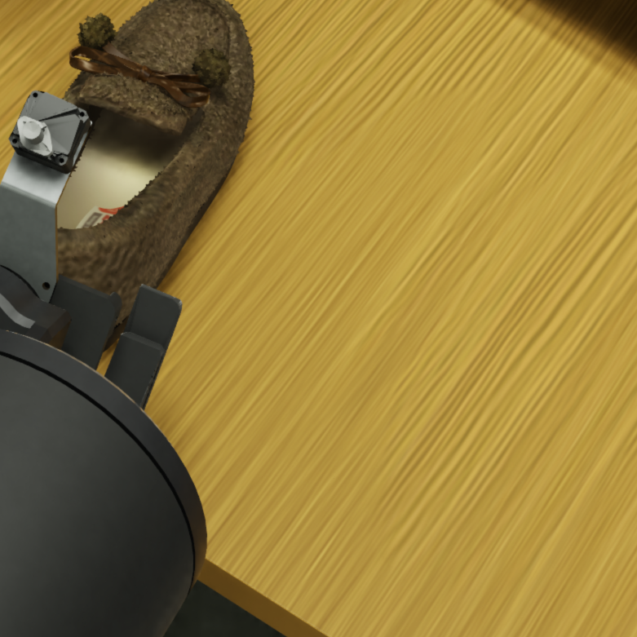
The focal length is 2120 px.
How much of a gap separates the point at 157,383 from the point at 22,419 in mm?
492

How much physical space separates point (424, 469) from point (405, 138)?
214 mm

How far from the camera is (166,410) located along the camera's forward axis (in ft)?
3.499

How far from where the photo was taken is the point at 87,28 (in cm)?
108.8

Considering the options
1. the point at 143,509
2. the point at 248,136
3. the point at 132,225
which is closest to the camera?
the point at 143,509

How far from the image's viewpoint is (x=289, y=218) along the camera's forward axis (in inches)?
45.18

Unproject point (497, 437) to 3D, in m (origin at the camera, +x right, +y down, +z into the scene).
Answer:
(0.092, 0.061, 1.093)

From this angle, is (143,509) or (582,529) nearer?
(143,509)

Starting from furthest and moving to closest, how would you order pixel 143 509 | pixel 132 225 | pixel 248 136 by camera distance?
1. pixel 248 136
2. pixel 132 225
3. pixel 143 509

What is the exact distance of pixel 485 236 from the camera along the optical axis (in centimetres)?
116.5

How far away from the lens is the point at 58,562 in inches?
22.24

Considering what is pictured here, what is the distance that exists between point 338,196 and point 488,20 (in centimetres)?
17.0

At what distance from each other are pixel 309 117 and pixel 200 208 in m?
0.113

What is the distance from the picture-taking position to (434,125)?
47.35 inches

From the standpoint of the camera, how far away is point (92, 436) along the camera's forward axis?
1.933 feet

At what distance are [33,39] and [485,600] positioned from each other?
1.340ft

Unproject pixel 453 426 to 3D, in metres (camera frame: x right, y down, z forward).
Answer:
(0.070, 0.056, 1.092)

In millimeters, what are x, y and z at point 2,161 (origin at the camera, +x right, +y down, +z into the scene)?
(-170, -84, 1135)

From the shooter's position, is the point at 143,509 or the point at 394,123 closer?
the point at 143,509

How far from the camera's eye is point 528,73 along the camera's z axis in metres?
1.238

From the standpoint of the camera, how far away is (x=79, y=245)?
3.317 ft

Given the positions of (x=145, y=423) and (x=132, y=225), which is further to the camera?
(x=132, y=225)

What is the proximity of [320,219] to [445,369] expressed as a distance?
0.111 m
